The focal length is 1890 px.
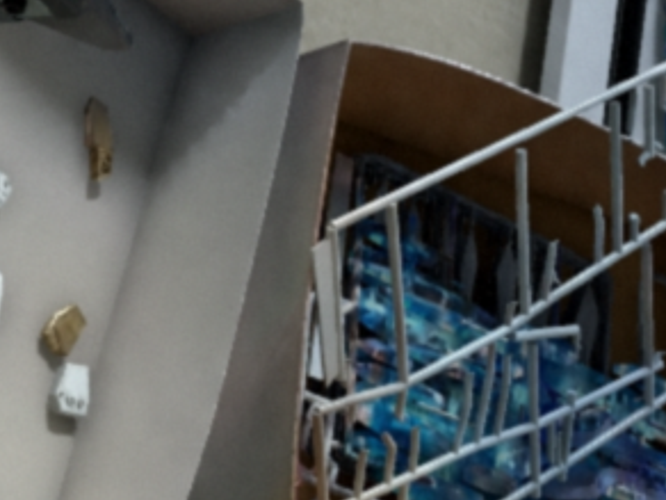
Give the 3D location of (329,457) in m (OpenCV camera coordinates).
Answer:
(-0.001, 0.074, 0.673)

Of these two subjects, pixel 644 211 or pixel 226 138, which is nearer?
pixel 226 138

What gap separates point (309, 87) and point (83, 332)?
115 millimetres

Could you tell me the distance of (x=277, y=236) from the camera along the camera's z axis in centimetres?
64.1

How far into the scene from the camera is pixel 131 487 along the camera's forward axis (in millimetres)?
599

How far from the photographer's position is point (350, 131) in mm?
728

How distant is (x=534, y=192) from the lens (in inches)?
31.06

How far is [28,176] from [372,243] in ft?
0.544

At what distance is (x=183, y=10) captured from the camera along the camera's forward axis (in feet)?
2.184

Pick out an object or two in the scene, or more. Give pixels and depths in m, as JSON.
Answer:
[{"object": "white model kit runner", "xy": [327, 311], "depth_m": 0.623}]

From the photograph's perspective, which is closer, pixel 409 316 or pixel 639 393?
pixel 409 316

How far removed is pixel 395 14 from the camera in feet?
2.578

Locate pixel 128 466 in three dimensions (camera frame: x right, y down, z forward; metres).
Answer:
(-0.066, 0.070, 0.604)

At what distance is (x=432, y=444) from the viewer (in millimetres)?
703

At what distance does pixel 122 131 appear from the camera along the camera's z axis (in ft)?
2.124

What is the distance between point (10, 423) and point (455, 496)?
0.625 ft

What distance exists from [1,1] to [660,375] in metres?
0.490

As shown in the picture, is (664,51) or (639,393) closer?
(639,393)
